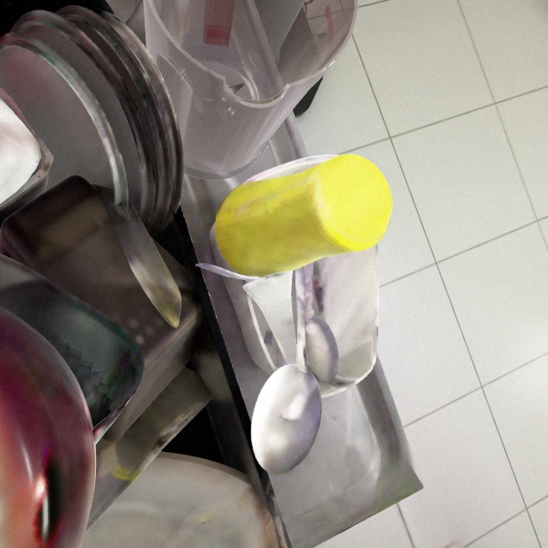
From the yellow cup located at (275, 217) to the spoon located at (276, 425) it is 6.5in.
The 3D distance between point (156, 238) and point (62, 121) comes to 5.2in.
Out of the spoon located at (276, 425) and the yellow cup located at (275, 217), closest to the camera is the yellow cup.
Between point (205, 509) and point (62, 121), the one lying at greater depth is point (205, 509).
Weighing point (74, 507) against point (219, 528) for camera distance, the nearer is point (74, 507).
